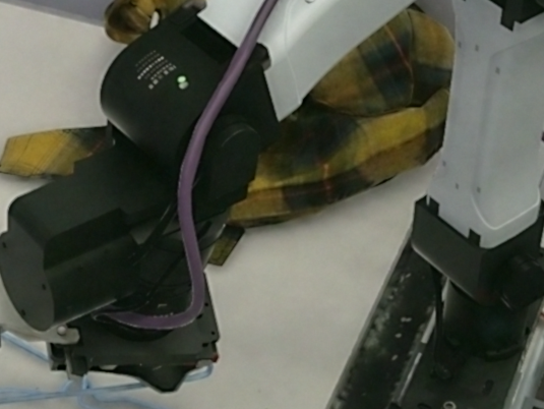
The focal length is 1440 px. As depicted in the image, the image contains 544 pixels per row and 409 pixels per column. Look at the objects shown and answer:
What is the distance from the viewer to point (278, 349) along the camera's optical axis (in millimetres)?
1148

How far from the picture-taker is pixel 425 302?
120.0 cm

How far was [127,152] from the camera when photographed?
764mm

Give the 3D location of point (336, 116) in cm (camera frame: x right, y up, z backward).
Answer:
(5.4, 7.5, -124.2)

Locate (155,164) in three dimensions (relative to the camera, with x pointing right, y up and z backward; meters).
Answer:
(-0.062, 0.021, -0.759)

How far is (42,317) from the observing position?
737 mm

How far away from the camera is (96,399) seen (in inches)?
43.49

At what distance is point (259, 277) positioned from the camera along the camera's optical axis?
3.945 ft

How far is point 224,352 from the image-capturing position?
3.757 ft

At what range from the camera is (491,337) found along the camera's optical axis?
1.087 meters

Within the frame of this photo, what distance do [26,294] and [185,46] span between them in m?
0.152

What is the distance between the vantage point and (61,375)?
1126 mm

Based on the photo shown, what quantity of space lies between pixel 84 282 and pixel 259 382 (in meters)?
0.416

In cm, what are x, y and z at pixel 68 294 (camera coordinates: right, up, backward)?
(-10.3, -4.6, -72.5)
